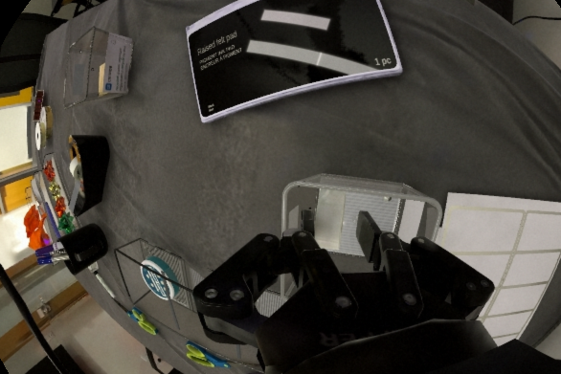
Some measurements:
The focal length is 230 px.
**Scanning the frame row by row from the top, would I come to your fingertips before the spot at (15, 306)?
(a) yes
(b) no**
a

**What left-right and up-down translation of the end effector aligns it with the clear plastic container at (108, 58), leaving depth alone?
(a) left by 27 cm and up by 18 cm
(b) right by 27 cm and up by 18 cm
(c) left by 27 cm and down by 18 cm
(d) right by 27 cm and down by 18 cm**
a

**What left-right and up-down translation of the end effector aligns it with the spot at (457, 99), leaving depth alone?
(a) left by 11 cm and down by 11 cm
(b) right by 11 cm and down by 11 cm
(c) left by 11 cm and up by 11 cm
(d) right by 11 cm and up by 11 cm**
d

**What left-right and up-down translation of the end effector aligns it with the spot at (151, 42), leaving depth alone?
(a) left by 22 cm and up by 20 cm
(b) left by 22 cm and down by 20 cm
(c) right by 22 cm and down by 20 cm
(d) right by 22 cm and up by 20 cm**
a

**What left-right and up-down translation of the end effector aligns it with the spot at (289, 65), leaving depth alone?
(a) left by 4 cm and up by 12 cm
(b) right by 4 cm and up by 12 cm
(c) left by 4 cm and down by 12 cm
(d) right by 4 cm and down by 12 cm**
a

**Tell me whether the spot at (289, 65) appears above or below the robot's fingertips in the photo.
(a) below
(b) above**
b

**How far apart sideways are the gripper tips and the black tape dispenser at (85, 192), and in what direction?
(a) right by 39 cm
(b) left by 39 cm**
b

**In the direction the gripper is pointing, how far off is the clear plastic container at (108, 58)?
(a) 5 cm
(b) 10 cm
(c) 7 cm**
c

